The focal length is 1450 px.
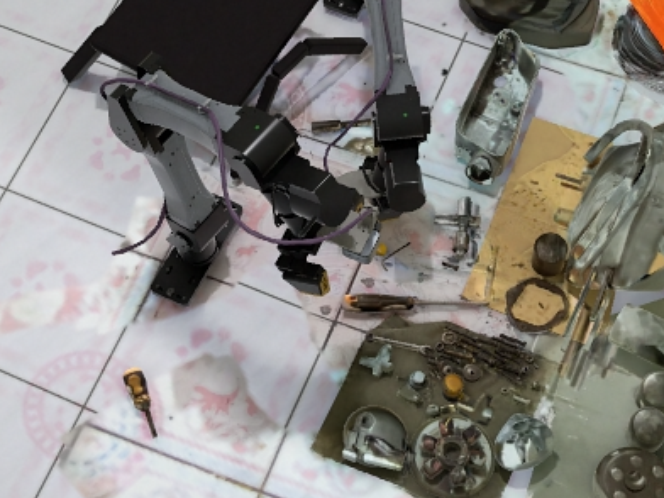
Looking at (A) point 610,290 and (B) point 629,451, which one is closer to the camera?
(B) point 629,451

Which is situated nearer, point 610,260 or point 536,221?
point 610,260

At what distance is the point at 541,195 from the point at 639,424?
1.415 ft

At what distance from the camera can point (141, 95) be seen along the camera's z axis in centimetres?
191.5

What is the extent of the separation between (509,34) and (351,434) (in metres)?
0.751

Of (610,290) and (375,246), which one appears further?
(610,290)

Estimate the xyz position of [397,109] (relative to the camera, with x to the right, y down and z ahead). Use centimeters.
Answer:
(9.6, -20.6, 213.3)

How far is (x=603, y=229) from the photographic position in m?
2.222

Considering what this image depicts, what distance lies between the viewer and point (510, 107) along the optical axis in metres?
2.438

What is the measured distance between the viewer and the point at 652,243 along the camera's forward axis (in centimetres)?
215.9

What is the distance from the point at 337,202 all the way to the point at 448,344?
19.87 inches

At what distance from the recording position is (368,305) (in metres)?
2.264

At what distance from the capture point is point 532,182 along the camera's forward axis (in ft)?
7.826

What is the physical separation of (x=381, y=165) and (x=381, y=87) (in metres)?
0.148

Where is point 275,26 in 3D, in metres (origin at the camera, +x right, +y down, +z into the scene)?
(-0.093, -0.364, 2.360)

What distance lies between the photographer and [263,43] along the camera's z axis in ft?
7.697

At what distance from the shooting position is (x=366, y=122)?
243.7 cm
